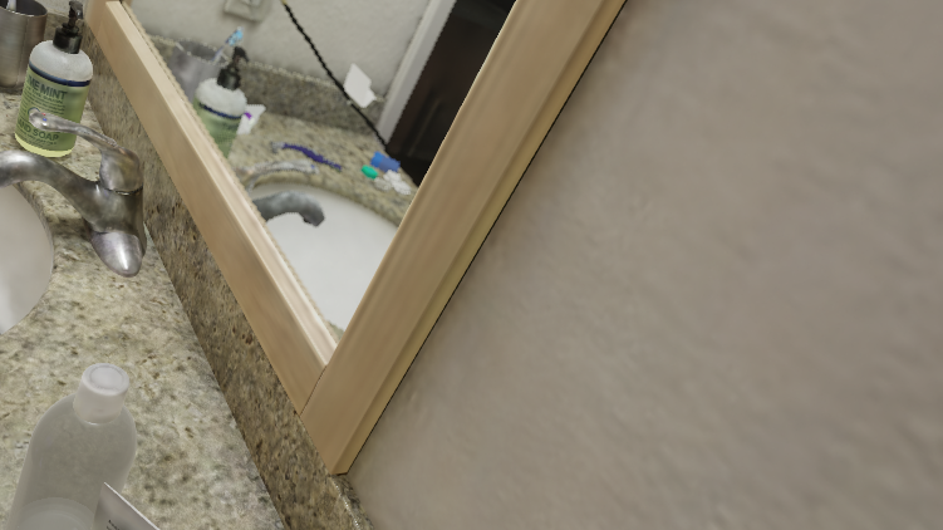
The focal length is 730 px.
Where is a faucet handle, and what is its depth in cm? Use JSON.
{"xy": [116, 172], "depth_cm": 75.3}
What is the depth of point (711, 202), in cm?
33.6
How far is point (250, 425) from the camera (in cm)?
63.4
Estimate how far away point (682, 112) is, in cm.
34.9
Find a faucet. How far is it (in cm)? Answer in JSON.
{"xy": [119, 211], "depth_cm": 77.0}
